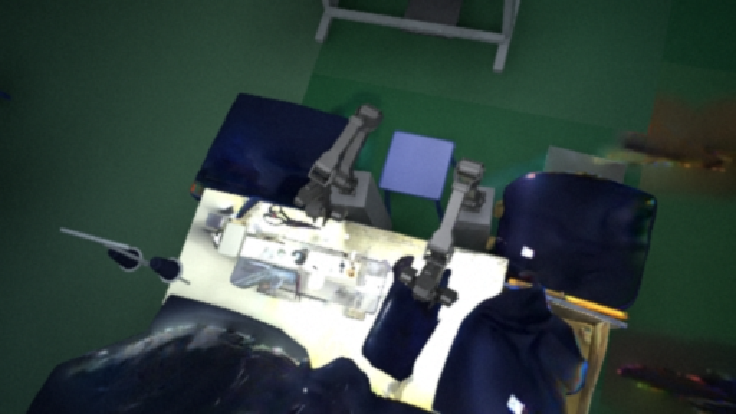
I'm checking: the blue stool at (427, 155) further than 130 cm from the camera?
yes
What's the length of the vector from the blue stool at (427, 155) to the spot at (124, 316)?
around 169 cm
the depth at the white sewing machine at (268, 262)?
around 213 cm
